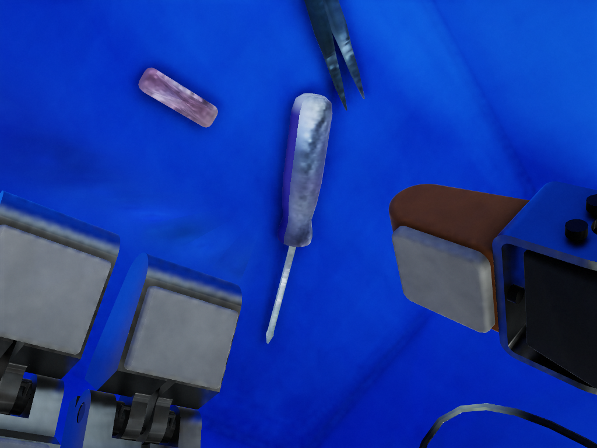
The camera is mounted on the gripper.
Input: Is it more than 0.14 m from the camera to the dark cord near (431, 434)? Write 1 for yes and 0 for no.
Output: 1
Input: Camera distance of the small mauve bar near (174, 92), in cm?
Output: 30.4 cm
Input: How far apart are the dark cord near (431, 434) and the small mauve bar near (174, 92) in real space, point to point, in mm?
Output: 236 mm
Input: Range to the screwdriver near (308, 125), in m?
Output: 0.340 m
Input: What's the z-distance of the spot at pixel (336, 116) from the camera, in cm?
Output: 37.5 cm
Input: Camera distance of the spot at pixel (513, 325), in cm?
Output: 12.2 cm
